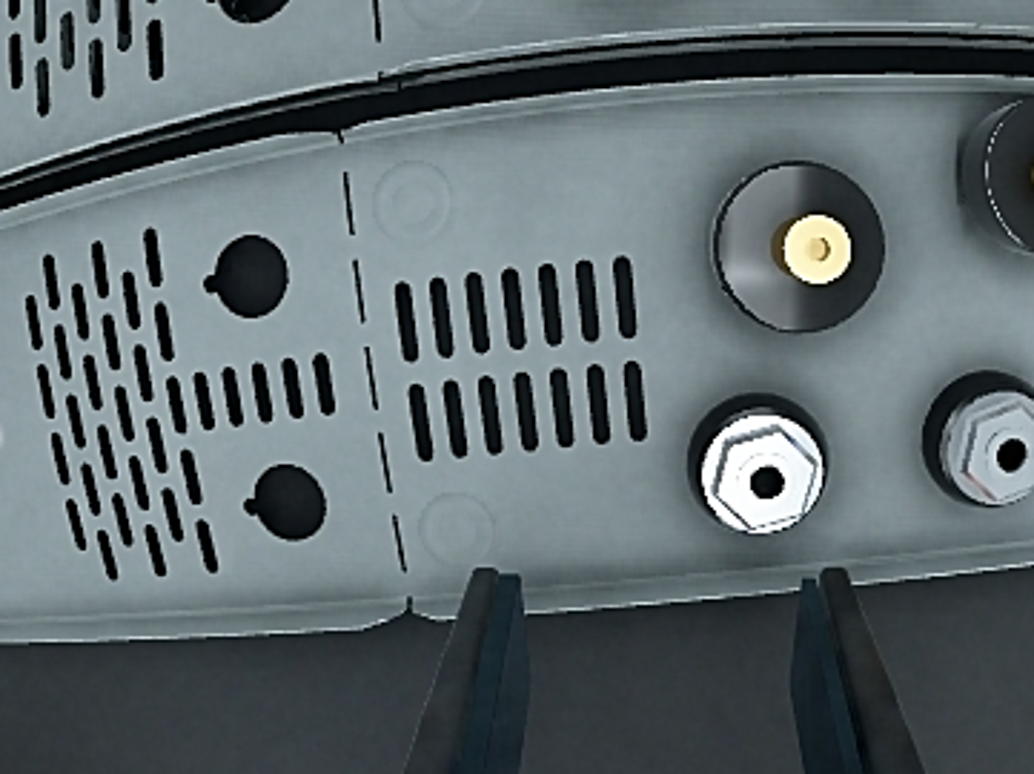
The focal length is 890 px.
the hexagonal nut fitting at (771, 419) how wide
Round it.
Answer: 3 centimetres.
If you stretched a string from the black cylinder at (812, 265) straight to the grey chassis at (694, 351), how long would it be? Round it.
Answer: 4 centimetres.
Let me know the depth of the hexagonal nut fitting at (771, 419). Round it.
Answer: 17 centimetres.
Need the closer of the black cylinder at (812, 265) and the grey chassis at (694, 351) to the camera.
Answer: The black cylinder.
